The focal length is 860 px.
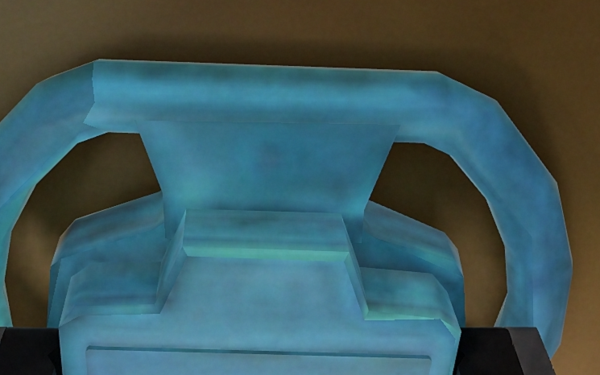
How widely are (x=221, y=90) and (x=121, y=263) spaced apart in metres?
0.032

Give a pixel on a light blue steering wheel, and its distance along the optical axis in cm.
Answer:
[257, 161], 12.7 cm

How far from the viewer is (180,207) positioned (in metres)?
0.128

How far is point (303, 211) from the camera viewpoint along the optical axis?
0.424 ft

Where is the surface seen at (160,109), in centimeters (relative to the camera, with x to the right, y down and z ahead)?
(-2.0, -1.1, 12.4)

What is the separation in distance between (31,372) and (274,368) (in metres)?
0.036

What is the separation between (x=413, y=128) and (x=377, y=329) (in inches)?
1.19

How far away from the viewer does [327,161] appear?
128 mm

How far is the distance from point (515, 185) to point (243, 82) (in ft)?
0.147

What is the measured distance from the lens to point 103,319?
12.5cm

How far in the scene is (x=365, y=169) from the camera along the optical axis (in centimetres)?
12.8

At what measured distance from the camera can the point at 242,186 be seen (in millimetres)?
127

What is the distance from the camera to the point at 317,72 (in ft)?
0.418

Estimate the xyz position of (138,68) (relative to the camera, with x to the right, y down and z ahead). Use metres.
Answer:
(-0.024, -0.017, 0.125)

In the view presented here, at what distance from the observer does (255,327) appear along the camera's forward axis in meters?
0.127
